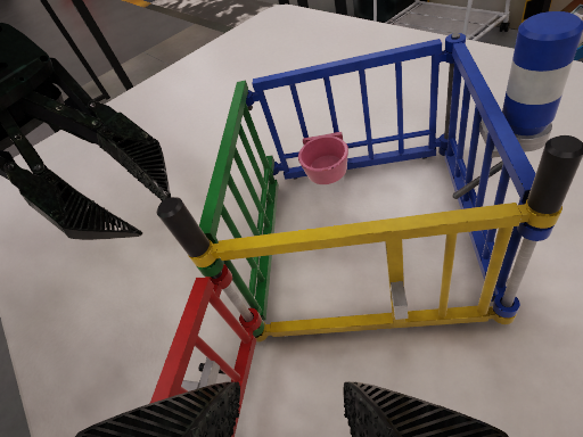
Tell me how much farther the gripper must advance to line up with the gate at pixel x=317, y=237. Report lengths in centimetres. -> ~5.8 centimeters.
How far forward of the tool tip is the bottle, along the tool axis? Report lengths in centimetres. -> ~7.0 centimeters.
Which of the red barred panel at pixel x=188, y=322 and the panel at pixel x=241, y=109 is closer to the fingertips? -> The red barred panel.
If I want the fingers aimed exactly at the bottle, how do I shift them without going forward? Report lengths in centimetres. -> 12.7 centimeters to the right / 13.5 centimeters up.
